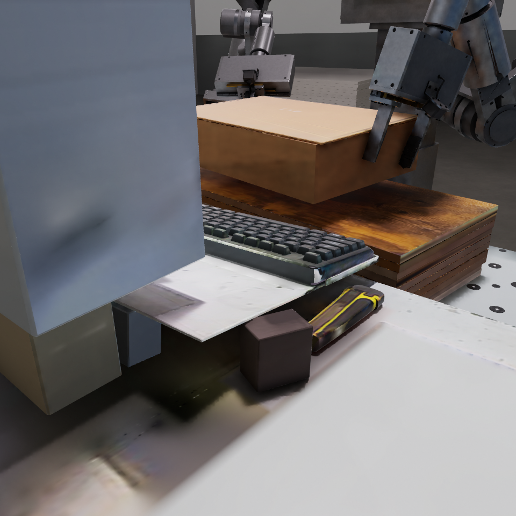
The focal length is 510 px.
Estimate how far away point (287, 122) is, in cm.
81.1
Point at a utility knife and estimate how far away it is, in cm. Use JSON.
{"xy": [326, 325], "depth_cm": 49.2}
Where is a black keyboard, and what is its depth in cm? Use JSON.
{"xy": [239, 236], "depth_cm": 57.9}
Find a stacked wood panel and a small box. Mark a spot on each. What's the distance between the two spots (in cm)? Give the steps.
Stacked wood panel: at (366, 272), depth ≈ 70.7 cm
Small box: at (267, 367), depth ≈ 42.1 cm
Gap across the image ≈ 19.1 cm
Depth gap = 70.7 - 42.1 = 28.6 cm
Straight-line distance = √(gap across the image² + depth gap²) = √(19.1² + 28.6²) = 34.4 cm
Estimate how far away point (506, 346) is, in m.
0.480
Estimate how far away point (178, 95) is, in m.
0.385
